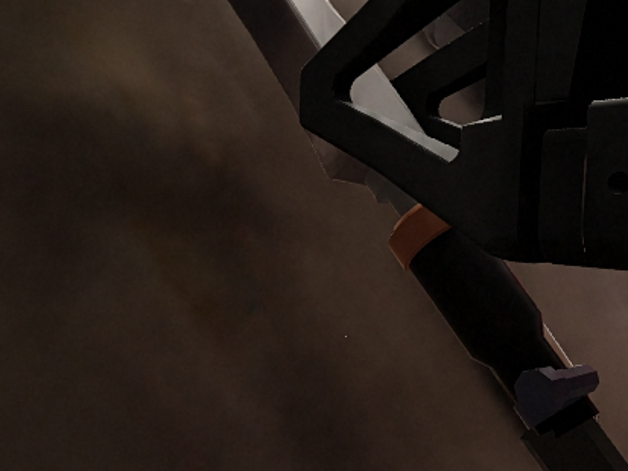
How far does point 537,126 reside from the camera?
0.099 meters

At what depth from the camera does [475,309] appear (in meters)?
0.139

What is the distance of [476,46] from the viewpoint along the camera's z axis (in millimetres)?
162

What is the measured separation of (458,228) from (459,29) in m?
0.292

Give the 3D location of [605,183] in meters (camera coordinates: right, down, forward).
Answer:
(0.032, -0.006, 0.074)

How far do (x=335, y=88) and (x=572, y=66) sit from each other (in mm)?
67

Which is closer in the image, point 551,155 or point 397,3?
point 551,155

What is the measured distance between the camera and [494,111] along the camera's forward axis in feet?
0.361

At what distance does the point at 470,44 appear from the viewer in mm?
163

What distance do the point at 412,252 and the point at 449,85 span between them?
0.157 feet

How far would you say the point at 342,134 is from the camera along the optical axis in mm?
147

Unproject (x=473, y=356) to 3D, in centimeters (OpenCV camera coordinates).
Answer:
(3.4, 2.6, 14.2)

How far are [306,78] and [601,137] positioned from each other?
9.5 centimetres

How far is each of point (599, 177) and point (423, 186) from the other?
47mm

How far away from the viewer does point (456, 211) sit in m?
0.109

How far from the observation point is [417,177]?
12.1 cm

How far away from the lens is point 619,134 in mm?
73

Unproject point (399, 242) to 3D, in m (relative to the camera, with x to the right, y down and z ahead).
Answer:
(0.019, 0.002, 0.150)

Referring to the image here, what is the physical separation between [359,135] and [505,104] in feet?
0.154
